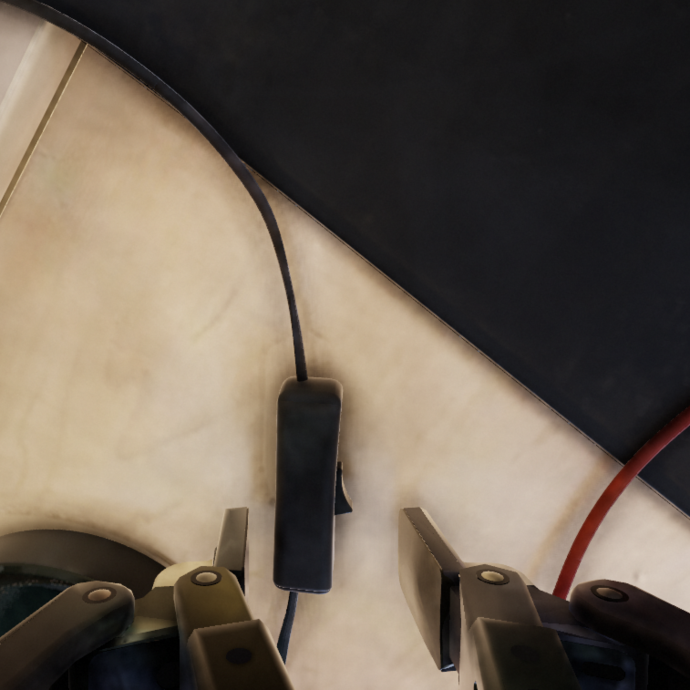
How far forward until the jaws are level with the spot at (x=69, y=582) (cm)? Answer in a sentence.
The approach-axis offset between the TCP and the spot at (x=69, y=582) is 0.5 cm.

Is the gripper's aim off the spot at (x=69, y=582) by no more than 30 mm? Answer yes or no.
no

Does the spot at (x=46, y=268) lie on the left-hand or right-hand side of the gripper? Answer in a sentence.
The side of the gripper that the spot at (x=46, y=268) is on is the left.

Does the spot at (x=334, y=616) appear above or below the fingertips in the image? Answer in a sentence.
In the image, the spot at (x=334, y=616) is below the fingertips.

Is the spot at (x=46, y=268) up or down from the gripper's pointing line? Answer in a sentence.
For pointing at the spot at (x=46, y=268), the required vertical shift in the end effector's frame is up.

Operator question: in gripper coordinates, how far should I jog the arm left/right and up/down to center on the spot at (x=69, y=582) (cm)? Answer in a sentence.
To line the gripper up with the spot at (x=69, y=582) in its own frame, it should move 7.2 cm left and 1.4 cm down.

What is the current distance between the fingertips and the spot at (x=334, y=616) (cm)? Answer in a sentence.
Right now, the spot at (x=334, y=616) is 3.6 cm from the gripper tips.

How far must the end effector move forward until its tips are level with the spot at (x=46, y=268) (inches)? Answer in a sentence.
Along where the gripper points, the separation between its tips and the spot at (x=46, y=268) is 0.5 in.

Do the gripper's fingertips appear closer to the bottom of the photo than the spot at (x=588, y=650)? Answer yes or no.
No.

